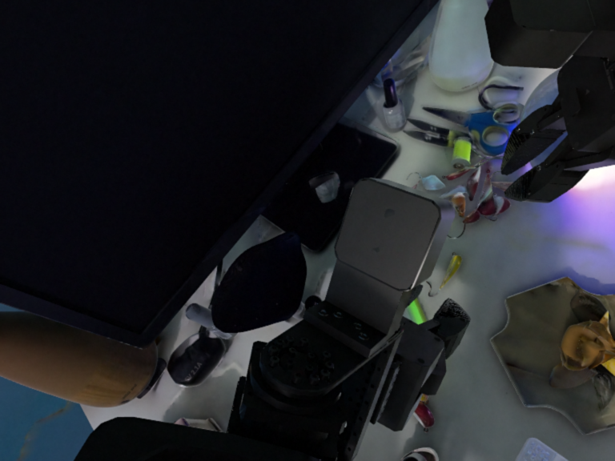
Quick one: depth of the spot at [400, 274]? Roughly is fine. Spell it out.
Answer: eighteen centimetres
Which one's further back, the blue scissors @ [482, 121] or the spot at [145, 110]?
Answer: the blue scissors @ [482, 121]
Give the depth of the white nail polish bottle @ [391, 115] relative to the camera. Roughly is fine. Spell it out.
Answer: fifty-four centimetres
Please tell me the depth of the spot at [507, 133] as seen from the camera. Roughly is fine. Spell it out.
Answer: forty-nine centimetres
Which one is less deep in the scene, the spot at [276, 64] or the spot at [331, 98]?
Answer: the spot at [276, 64]
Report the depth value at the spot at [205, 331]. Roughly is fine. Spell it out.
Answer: forty-nine centimetres
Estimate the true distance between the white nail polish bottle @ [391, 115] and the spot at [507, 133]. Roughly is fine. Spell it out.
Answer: fifteen centimetres
